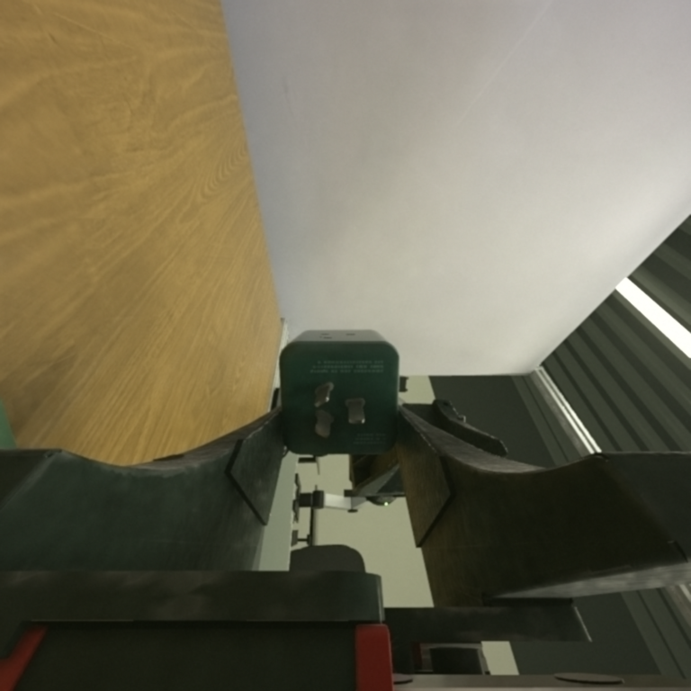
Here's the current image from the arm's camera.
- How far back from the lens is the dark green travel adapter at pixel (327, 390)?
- 4.4 in.
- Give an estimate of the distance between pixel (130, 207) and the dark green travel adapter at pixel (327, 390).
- 7.5 in.
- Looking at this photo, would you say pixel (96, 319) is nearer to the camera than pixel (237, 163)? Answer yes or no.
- Yes.
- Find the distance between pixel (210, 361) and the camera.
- 11.6 in.
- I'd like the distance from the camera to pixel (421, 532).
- 3.8 in.
